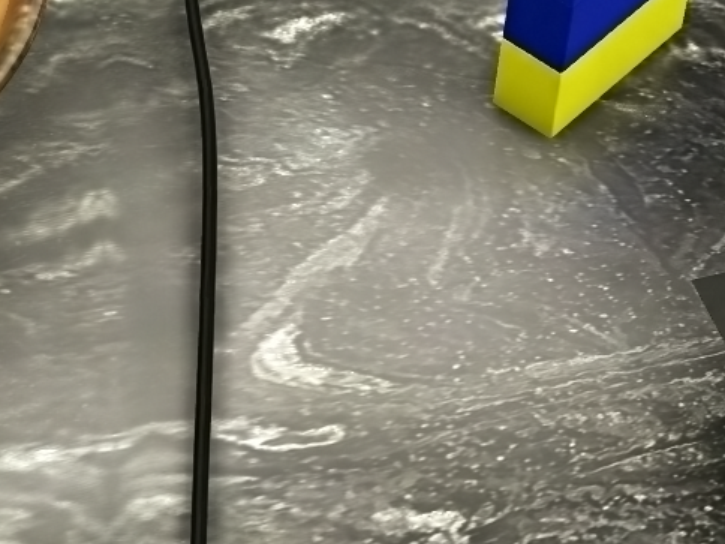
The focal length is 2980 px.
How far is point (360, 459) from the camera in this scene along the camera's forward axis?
1130 millimetres

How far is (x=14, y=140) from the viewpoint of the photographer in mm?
1228

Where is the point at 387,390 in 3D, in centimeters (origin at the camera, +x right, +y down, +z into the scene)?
(0.9, 4.6, 115.4)

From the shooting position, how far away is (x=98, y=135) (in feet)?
4.046

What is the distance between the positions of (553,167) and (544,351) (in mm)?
101

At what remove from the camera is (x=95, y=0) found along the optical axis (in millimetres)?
1287

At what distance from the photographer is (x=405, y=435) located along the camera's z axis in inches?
44.87

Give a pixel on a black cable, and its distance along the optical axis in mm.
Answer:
(199,59), 1242 mm

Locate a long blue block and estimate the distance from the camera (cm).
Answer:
(544, 35), 121.6 cm

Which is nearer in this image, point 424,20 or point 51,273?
point 51,273

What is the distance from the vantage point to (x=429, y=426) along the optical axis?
1143mm

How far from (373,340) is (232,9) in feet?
0.639

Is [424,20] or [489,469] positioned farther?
[424,20]

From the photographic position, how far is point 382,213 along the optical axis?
3.989 ft

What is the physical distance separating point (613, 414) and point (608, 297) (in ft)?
0.197

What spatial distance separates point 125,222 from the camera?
120.2 centimetres

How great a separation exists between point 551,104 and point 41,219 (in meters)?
0.217

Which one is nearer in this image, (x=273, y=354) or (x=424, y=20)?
(x=273, y=354)

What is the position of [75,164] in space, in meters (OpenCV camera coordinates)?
(-0.118, -0.044, 1.222)
